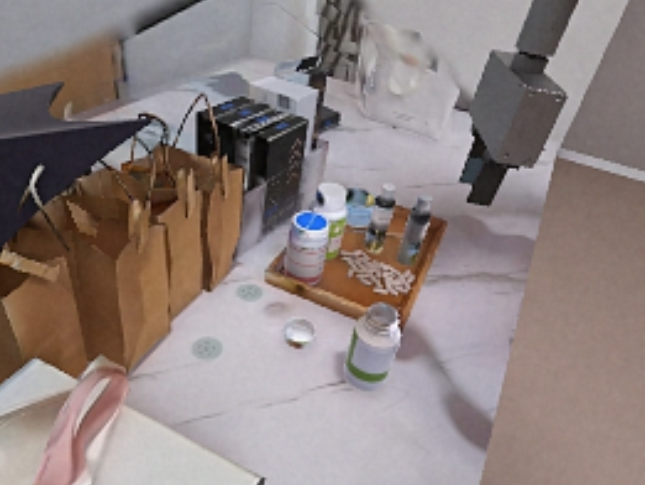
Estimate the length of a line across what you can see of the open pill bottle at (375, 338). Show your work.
True size ≈ 9.7 cm
Endpoints: (359, 388), (387, 304)
Size in pixels = √((387 − 359)² + (388 − 304)²) = 89 px
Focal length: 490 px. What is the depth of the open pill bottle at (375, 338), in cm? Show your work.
Depth = focal length × true size / size in pixels = 490 × 9.7 / 89 = 53.4 cm
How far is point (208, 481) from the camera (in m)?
0.349
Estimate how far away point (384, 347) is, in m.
0.499
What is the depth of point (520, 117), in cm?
51.1
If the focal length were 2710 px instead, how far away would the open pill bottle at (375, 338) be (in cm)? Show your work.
Depth = focal length × true size / size in pixels = 2710 × 9.7 / 89 = 295.4 cm
